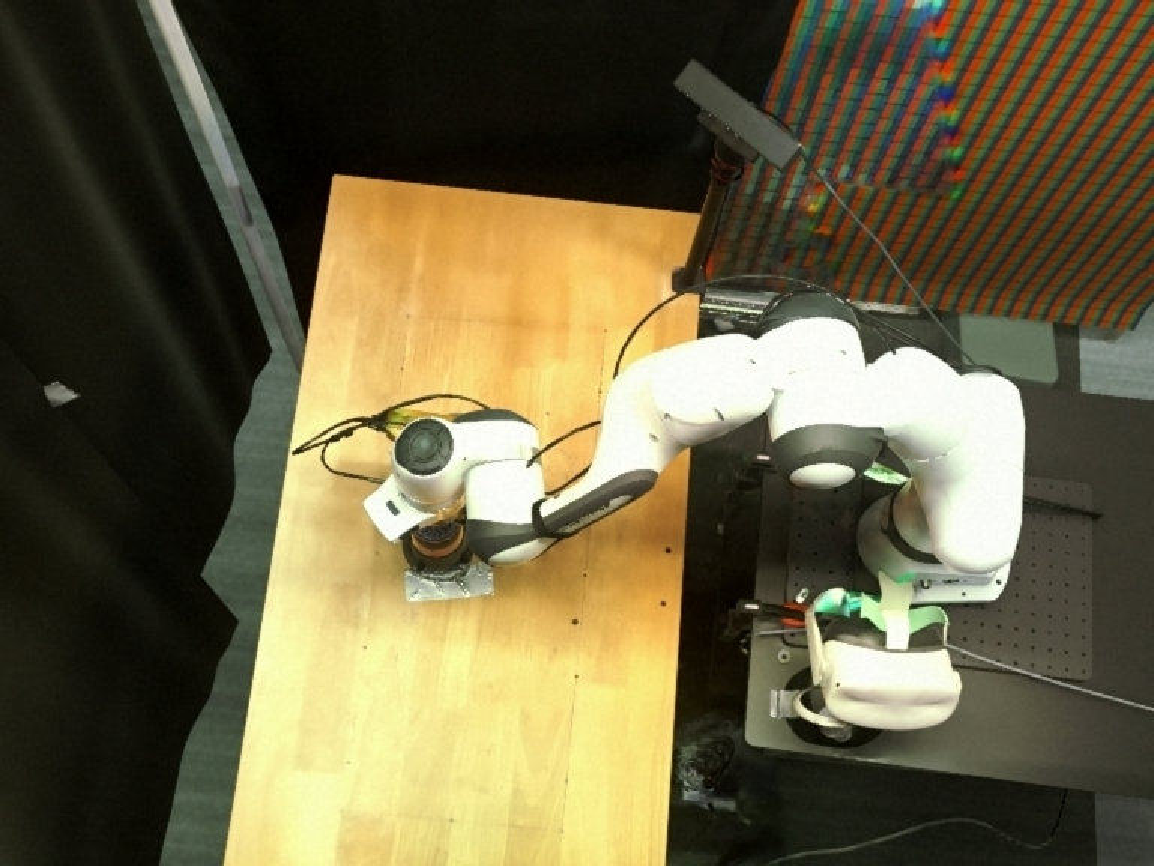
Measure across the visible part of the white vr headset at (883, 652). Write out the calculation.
Physical size ≈ 18.2 cm
Edges: (811, 667), (944, 641)
Size in pixels = √((944 − 811)² + (667 − 641)²) = 136 px
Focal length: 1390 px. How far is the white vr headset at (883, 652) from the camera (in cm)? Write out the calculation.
Distance = focal length × physical size / size in pixels = 1390 × 18.2 / 136 = 186.0 cm
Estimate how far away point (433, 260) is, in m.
2.17
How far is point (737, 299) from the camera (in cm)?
303.9
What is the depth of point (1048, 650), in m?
2.03
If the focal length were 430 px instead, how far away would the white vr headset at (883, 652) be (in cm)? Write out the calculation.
Distance = focal length × physical size / size in pixels = 430 × 18.2 / 136 = 57.5 cm
